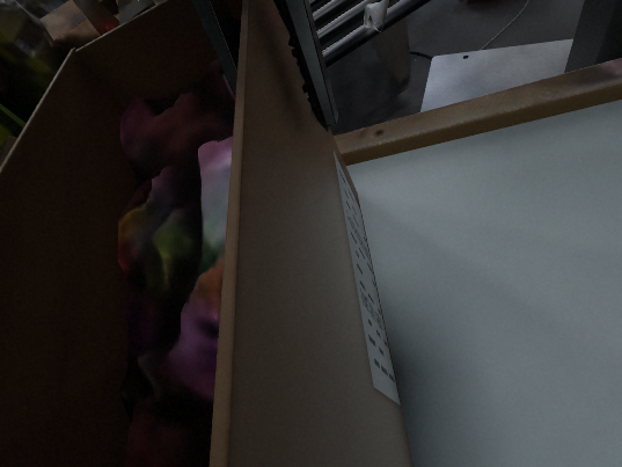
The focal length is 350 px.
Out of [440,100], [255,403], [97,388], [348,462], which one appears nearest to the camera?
[255,403]

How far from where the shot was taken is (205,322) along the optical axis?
0.459 feet

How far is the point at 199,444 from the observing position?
135 millimetres

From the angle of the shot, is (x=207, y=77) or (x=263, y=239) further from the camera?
(x=207, y=77)

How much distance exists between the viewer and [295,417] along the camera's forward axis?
0.066 meters

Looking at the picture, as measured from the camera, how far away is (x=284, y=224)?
3.37 inches

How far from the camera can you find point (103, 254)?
15.2 centimetres

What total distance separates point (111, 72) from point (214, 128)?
2.58 inches

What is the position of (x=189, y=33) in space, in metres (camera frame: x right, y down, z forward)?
(-0.060, -0.098, 0.155)

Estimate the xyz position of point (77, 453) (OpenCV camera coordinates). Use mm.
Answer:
(-86, 80, 124)

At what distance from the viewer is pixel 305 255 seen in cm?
9.6

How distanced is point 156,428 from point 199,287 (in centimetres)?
5.5

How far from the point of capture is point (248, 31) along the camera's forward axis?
0.318ft

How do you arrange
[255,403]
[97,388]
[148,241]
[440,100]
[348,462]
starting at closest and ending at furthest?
1. [255,403]
2. [348,462]
3. [97,388]
4. [148,241]
5. [440,100]

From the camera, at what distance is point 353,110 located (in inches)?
44.66

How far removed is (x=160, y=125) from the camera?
6.82 inches

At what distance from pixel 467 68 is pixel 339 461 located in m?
0.728

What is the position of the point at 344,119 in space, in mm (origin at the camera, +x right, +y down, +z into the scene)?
(105, -384, 1146)

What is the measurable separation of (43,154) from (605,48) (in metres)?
0.420

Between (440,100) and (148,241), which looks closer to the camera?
(148,241)

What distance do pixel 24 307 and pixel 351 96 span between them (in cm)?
110.2

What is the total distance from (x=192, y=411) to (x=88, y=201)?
10.2 cm

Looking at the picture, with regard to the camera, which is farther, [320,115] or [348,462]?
[320,115]
